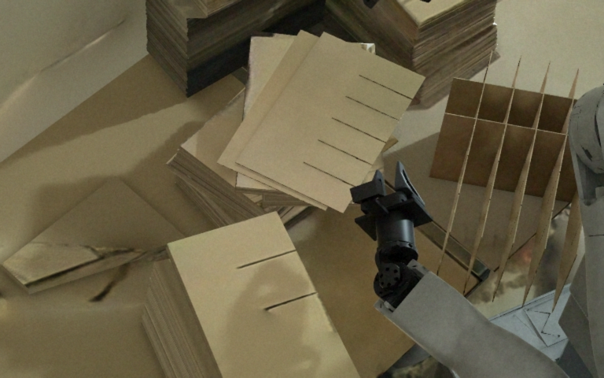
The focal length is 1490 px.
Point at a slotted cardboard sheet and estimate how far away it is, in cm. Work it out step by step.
Pixel: (326, 94)
Opposite edges: (283, 91), (381, 151)
Size in the image = sqrt((381 - 283)^2 + (151 - 91)^2) = 115 px
True size: about 20.0 cm
Distance = focal length * true size / size in the image = 1490 * 20.0 / 115 = 259.1 cm
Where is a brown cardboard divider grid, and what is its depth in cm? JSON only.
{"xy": [492, 137], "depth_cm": 261.2}
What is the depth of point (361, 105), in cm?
253.5
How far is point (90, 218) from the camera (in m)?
2.633
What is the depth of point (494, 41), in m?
2.893
